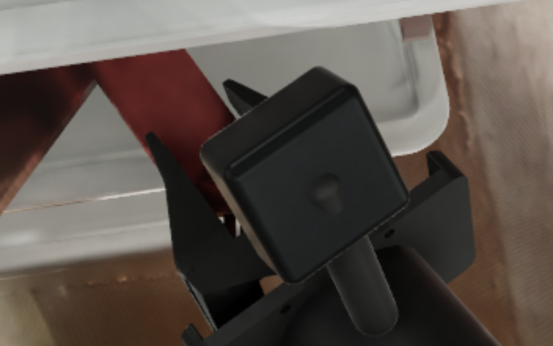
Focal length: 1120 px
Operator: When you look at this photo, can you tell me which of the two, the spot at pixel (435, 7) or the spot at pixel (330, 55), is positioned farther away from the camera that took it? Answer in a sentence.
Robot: Between the spot at pixel (435, 7) and the spot at pixel (330, 55), the more distant from the lens is the spot at pixel (330, 55).
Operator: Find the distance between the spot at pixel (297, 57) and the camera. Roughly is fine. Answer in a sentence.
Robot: The spot at pixel (297, 57) lies at roughly 18 inches from the camera.
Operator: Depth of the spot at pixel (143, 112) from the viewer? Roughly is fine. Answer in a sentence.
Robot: Relative to the camera, the spot at pixel (143, 112) sits at a depth of 17 inches.
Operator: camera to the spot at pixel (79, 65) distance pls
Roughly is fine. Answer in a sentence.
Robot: The picture puts the spot at pixel (79, 65) at a depth of 17 inches.
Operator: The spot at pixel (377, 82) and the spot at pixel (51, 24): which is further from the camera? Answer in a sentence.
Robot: When the spot at pixel (377, 82) and the spot at pixel (51, 24) are compared by camera distance, the farther is the spot at pixel (377, 82).
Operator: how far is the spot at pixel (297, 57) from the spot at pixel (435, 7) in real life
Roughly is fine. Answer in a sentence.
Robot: From the spot at pixel (435, 7) to the spot at pixel (297, 57) it is 7 inches.
